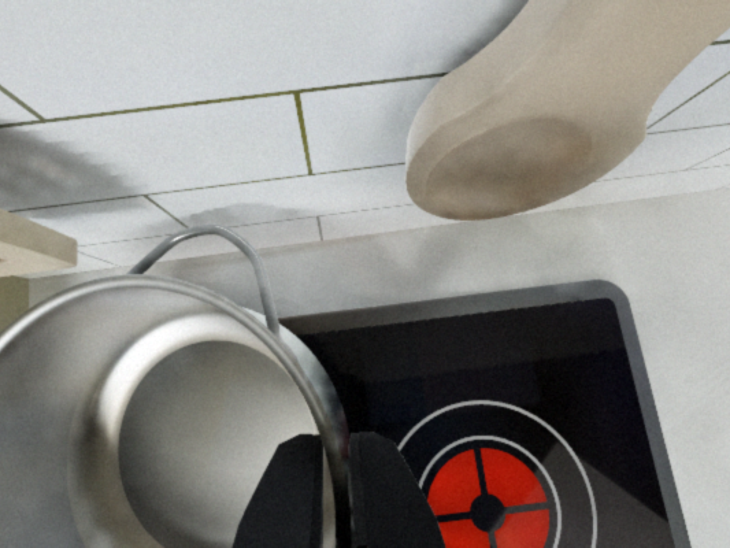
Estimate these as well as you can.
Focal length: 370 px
Relative to the camera, is pixel x=569, y=37 farther off than pixel x=219, y=462? Yes or no? Answer: No
Relative to the camera, is pixel x=111, y=360 farther off than the wooden spoon at x=511, y=119? Yes or no? Answer: Yes
Relative to the camera, is pixel x=370, y=52 farther off than pixel x=54, y=363? Yes or no? Answer: No
